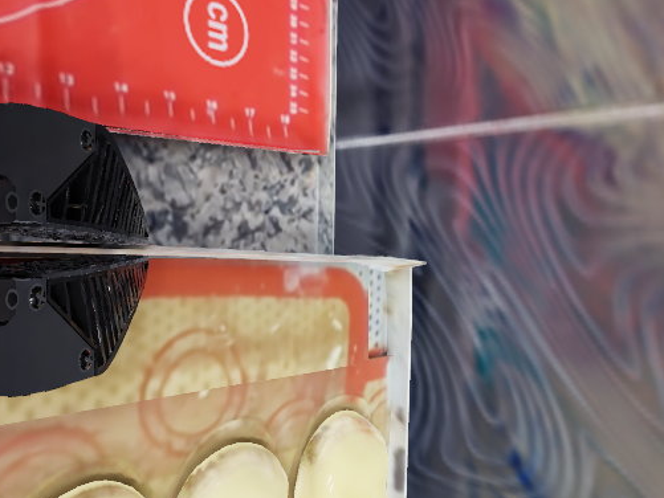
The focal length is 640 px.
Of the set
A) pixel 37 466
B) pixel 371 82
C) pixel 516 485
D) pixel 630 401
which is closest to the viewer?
pixel 37 466

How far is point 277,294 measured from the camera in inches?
10.36

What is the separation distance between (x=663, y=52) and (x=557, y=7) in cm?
6.2

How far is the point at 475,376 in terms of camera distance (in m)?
0.37

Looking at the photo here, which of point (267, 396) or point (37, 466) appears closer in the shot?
point (37, 466)

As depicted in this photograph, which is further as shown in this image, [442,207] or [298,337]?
[442,207]

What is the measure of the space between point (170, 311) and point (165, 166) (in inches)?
4.54

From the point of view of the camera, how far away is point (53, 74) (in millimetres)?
274

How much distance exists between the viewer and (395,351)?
318 millimetres

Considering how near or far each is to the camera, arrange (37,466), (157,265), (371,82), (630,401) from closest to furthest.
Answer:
(37,466), (157,265), (630,401), (371,82)

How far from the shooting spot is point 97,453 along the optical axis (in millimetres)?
209

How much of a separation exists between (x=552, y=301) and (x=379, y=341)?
0.321 ft

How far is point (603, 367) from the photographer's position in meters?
0.32

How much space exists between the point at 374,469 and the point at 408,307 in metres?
0.08

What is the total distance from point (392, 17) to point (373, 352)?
22.4 centimetres

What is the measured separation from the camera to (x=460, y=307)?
379 mm

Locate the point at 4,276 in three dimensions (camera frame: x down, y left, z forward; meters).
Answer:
(0.006, 0.068, 0.132)

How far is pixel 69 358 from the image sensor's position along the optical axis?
14.1 centimetres

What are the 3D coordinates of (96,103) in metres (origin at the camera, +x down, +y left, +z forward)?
(-0.065, 0.106, 0.286)

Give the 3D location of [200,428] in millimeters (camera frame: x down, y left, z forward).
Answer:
(67, 49, 237)

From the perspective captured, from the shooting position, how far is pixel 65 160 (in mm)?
139

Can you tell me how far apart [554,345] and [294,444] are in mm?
153

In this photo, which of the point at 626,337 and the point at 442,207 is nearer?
the point at 626,337
